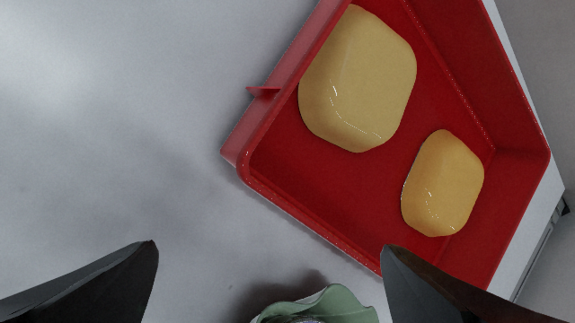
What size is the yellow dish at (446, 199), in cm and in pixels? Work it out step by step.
Actual size ~ 13.5 cm
Opposite edges: (421, 233), (462, 141)
Size in pixels = sqrt((462 - 421)**2 + (233 - 141)**2) = 101 px
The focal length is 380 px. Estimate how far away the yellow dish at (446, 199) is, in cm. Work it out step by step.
Distance = focal length * actual size / size in pixels = 380 * 13.5 / 101 = 50.8 cm
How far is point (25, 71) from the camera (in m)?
0.250
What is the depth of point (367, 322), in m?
0.422
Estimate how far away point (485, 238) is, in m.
0.551
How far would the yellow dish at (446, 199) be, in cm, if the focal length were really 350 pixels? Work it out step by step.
Distance = focal length * actual size / size in pixels = 350 * 13.5 / 101 = 46.8 cm
